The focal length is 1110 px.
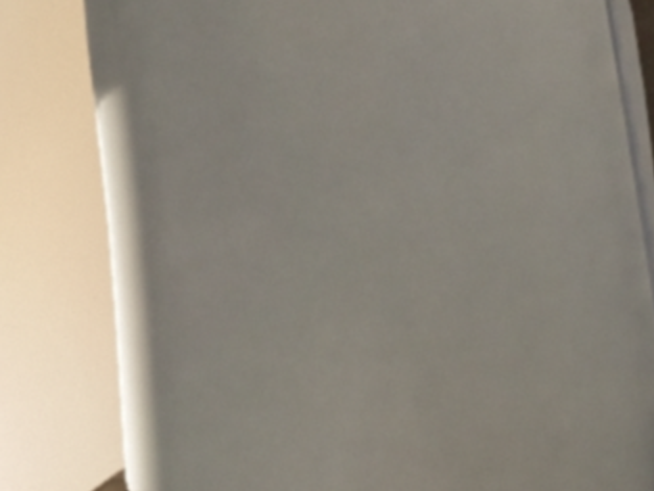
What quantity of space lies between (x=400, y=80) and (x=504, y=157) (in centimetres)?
1.4

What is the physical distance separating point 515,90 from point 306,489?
0.163 ft

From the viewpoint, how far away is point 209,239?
121 millimetres

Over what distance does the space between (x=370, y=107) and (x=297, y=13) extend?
14mm

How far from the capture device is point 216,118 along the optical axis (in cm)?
12.4

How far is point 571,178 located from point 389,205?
2.0 cm

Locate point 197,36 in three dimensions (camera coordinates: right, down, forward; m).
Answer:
(-0.015, -0.023, 0.125)

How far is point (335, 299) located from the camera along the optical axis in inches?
4.75

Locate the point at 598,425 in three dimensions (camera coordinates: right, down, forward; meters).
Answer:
(0.029, 0.019, 0.120)

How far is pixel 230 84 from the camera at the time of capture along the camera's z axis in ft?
0.408

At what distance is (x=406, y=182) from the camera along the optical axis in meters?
0.123

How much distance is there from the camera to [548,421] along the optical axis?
12.0 cm

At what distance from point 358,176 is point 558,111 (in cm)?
2.4

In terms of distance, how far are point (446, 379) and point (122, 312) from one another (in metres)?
0.036

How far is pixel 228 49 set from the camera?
125mm

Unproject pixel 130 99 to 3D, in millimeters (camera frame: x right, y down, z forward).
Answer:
(-22, -16, 124)

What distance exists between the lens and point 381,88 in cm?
12.5

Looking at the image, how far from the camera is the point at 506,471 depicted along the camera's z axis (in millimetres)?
118
